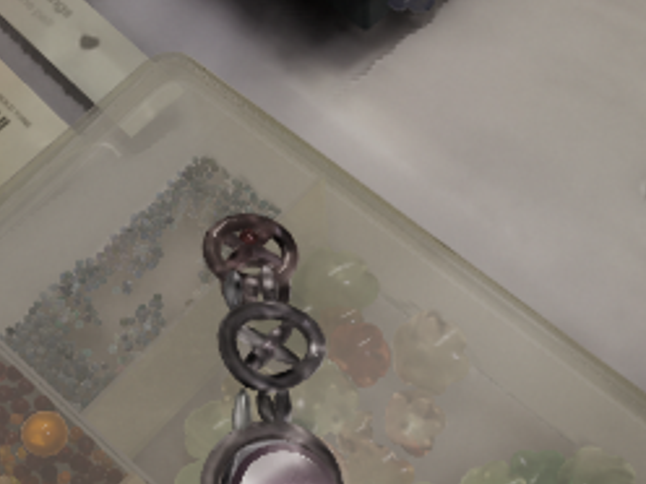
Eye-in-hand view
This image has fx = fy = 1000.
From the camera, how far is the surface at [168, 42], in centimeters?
About 25.6 cm.
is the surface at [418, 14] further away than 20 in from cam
no
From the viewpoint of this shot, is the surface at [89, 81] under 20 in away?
yes
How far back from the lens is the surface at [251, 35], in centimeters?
It's 25.6 cm away.
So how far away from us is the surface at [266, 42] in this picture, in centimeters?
It's 25.5 cm away.
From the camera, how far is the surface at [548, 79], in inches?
Roughly 9.7 in.
